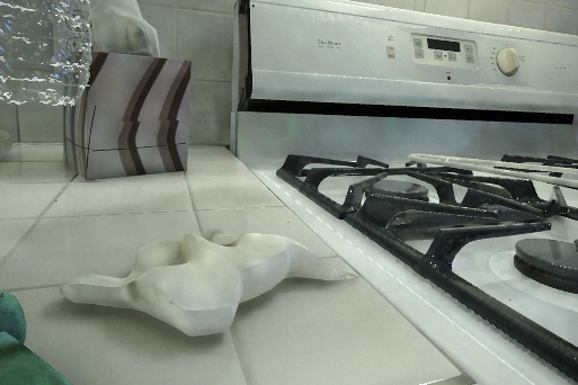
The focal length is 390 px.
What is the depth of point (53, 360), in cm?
14.2
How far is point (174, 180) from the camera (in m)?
0.42
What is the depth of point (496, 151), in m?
0.77
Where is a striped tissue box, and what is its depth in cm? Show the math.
Pixel: (138, 99)
Opposite edges: (63, 114), (189, 118)
Size in the image = √((189 - 63)² + (118 - 114)²) = 126 px
True size ≈ 14.2 cm
Depth = focal length × true size / size in the image = 390 × 14.2 / 126 = 44.0 cm
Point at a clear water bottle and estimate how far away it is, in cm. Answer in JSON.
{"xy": [36, 8], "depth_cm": 20.6}
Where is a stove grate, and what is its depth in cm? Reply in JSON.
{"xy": [290, 172], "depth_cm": 54.5}
